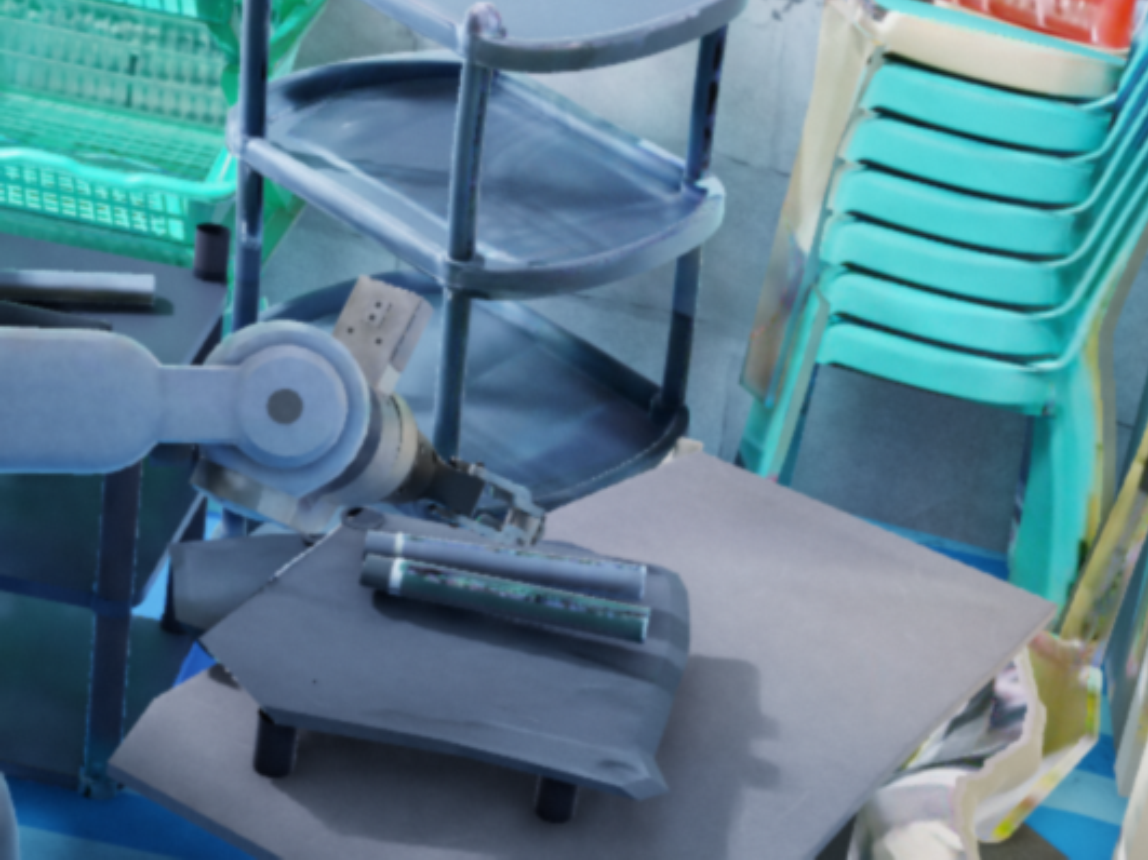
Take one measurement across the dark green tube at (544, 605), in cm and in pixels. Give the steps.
Real span ≈ 20.3 cm
Edge pixels: (361, 569), (646, 626)
Apparent span = sqrt((646 - 361)^2 + (626 - 569)^2) = 291 px
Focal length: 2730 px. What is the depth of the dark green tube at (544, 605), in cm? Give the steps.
Depth = focal length * real span / apparent span = 2730 * 20.3 / 291 = 190.4 cm
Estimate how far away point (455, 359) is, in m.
2.38
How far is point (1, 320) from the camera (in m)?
2.29
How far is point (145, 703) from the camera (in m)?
2.51
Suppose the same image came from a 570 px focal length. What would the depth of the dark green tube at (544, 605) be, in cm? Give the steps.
Depth = focal length * real span / apparent span = 570 * 20.3 / 291 = 39.8 cm
